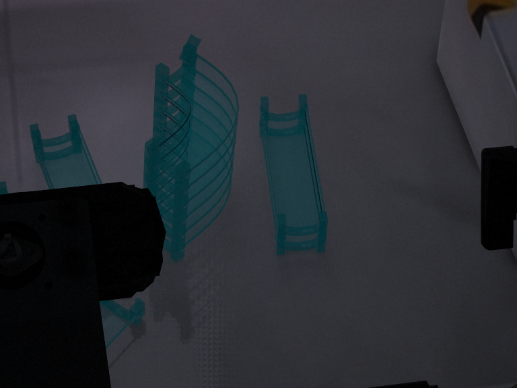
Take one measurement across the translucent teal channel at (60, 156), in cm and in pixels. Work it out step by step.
Real size ≈ 4.1 cm
Endpoints: (42, 163), (87, 146)
Size in the image = sqrt((87 - 42)^2 + (163 - 146)^2) = 48 px
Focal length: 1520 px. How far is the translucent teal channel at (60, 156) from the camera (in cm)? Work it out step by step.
Distance from the camera = focal length * real size / size in the image = 1520 * 4.1 / 48 = 129.8 cm
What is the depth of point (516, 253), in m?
1.238
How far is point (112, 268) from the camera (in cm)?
46.8
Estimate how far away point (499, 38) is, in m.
1.216
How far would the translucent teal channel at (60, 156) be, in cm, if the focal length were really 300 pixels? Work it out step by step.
Distance from the camera = focal length * real size / size in the image = 300 * 4.1 / 48 = 25.6 cm
